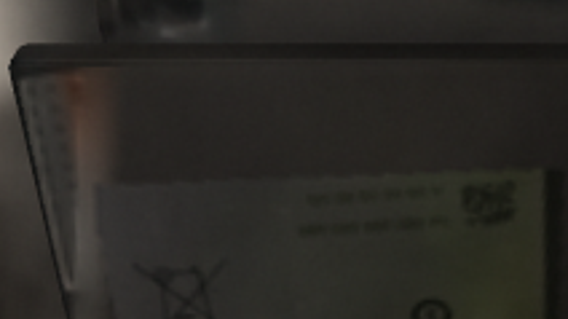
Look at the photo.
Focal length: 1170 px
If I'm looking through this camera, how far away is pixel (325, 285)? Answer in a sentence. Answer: Measured from the camera, pixel (325, 285) is 119 mm away.
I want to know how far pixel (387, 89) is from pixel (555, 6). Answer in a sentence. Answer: The vector from pixel (387, 89) to pixel (555, 6) has a length of 18 mm.
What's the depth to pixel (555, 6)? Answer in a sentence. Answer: Measured from the camera, pixel (555, 6) is 109 mm away.
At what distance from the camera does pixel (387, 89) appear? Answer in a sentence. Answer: Seen from the camera, pixel (387, 89) lies at a depth of 109 mm.
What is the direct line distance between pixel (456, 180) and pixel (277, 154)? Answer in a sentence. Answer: Pixel (456, 180) and pixel (277, 154) sit about 18 mm from each other.
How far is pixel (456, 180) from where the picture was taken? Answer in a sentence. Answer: Along the camera's viewing axis, pixel (456, 180) is 112 mm out.
